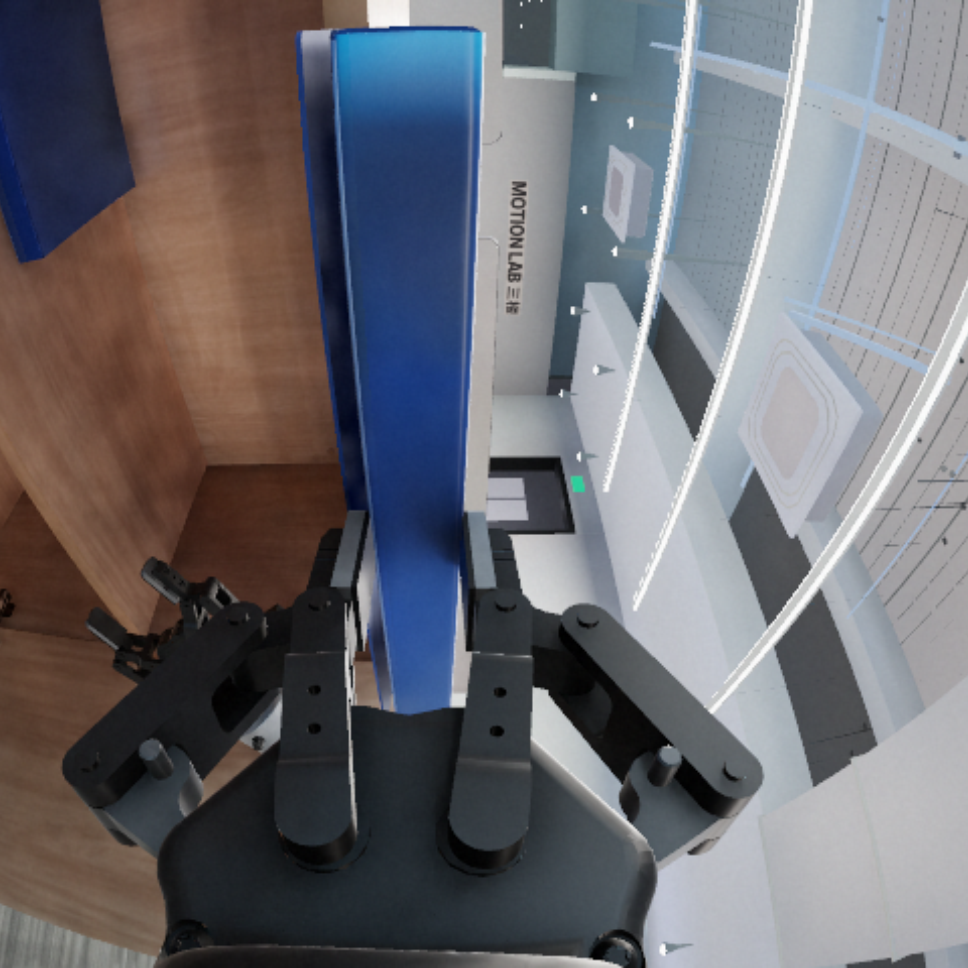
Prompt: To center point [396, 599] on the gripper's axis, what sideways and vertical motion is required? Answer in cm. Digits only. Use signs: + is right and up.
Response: [-0.7, -2.8]

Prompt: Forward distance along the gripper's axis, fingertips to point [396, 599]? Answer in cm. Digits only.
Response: 1.0

